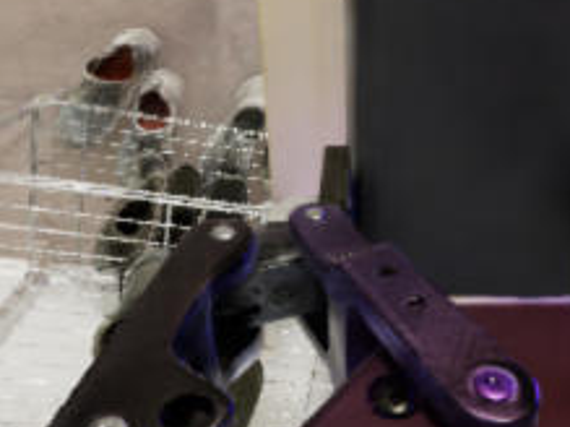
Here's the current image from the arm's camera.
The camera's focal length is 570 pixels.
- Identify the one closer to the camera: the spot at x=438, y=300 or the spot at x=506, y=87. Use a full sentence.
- In the depth comparison of the spot at x=438, y=300 and the spot at x=506, y=87, the closer one is the spot at x=438, y=300.
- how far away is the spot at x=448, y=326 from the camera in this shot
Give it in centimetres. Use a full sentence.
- In camera coordinates, the spot at x=448, y=326 has a depth of 8.2 centimeters.
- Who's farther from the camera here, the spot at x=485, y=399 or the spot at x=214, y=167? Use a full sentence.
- Seen from the camera, of the spot at x=485, y=399 and the spot at x=214, y=167 the further one is the spot at x=214, y=167.
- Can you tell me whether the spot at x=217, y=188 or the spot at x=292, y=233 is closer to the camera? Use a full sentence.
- Measured from the camera, the closer of the spot at x=217, y=188 and the spot at x=292, y=233 is the spot at x=292, y=233.
